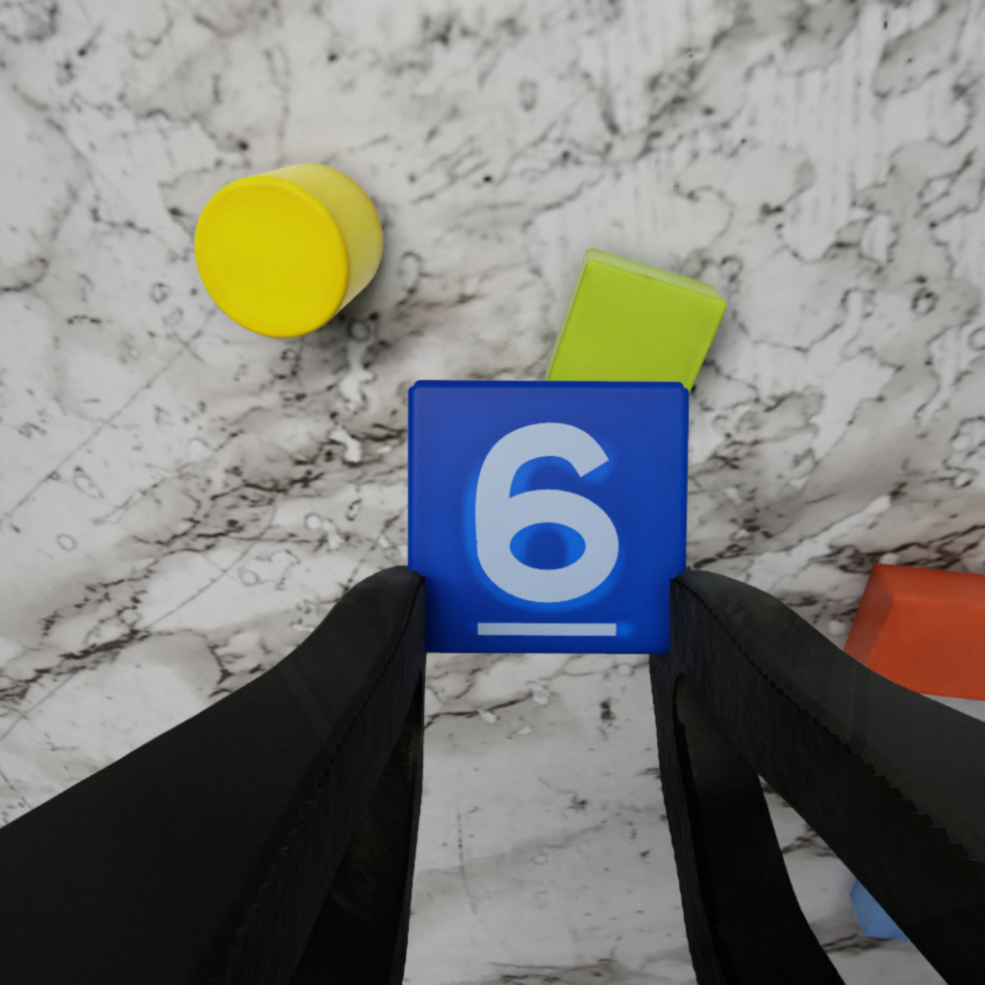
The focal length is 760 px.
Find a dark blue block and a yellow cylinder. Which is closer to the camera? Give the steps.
Dark blue block: pixel (498, 549), depth ≈ 8.0 cm
Yellow cylinder: pixel (270, 264), depth ≈ 14.2 cm
Comparison: 8.0 < 14.2
Closer to the camera: dark blue block
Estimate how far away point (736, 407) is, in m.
0.179
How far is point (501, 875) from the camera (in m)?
0.268
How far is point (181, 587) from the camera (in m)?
0.221
